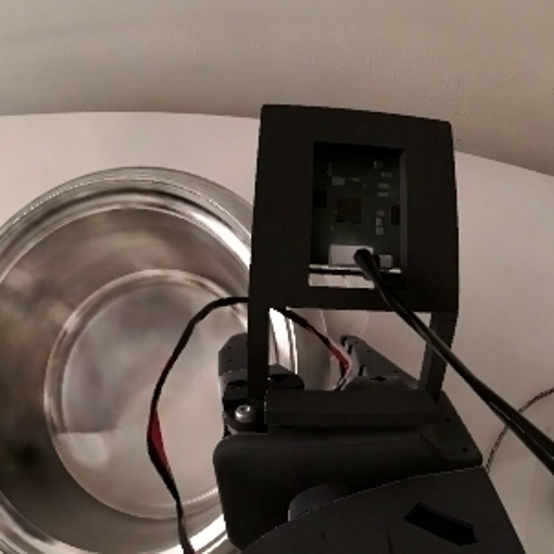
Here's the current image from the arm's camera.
Range to pixel [281, 147]? Give it in cm.
=> 9.0 centimeters.
For this photo, is pixel [233, 452] or pixel [19, 406] closer to the camera?
=> Pixel [233, 452].
Let me know the depth of pixel [199, 138]. Give it in cm.
=> 45.1 centimeters.
How far from the camera would you say pixel [525, 406] is? Give it in cm.
=> 30.0 centimeters.
Determine whether pixel [210, 465] is positioned at a distance of less than 10 centimeters from the camera.
=> Nope.
What depth does the camera see pixel [39, 134] at? Give it in cm.
=> 49.4 centimeters.
how far is it pixel [233, 452] to pixel [199, 138]
Give it in cm.
=> 42.6 centimeters.
